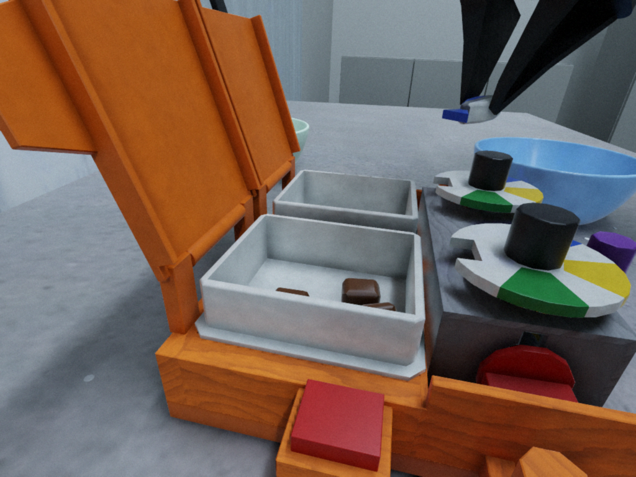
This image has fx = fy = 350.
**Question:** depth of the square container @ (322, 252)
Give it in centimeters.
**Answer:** 16.6 cm

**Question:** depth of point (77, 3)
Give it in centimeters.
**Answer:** 9.4 cm

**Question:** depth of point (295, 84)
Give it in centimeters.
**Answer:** 148.5 cm

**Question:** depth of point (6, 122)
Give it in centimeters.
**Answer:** 7.3 cm

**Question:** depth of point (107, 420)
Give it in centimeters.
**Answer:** 12.8 cm

